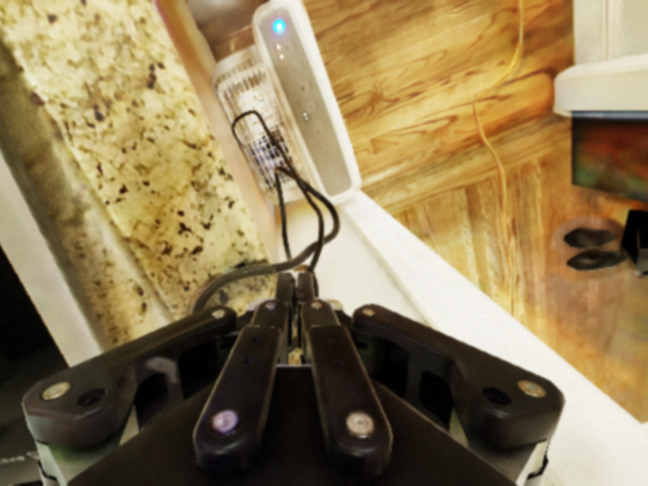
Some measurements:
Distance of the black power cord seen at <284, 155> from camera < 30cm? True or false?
False
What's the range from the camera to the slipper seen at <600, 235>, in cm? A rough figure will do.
Maybe 147cm.
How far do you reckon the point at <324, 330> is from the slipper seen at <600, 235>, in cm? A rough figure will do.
About 183cm, straight-line.
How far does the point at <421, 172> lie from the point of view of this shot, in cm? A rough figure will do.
The point at <421, 172> sits about 122cm away.
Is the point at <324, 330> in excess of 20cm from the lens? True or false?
False
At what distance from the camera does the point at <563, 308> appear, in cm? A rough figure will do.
Approximately 164cm.
